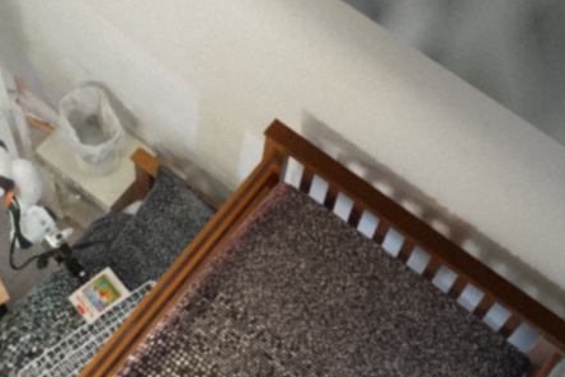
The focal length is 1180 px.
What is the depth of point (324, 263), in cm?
356.9
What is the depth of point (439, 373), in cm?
342.1
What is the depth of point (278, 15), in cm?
331.7
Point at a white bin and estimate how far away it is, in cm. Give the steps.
Position in the image: (100, 122)
Opposite edges: (68, 142), (116, 118)
Size in the image = sqrt((116 - 68)^2 + (142 - 118)^2) = 54 px
Real size: about 20.9 cm
Distance = focal length * real size / size in the image = 1180 * 20.9 / 54 = 456.7 cm
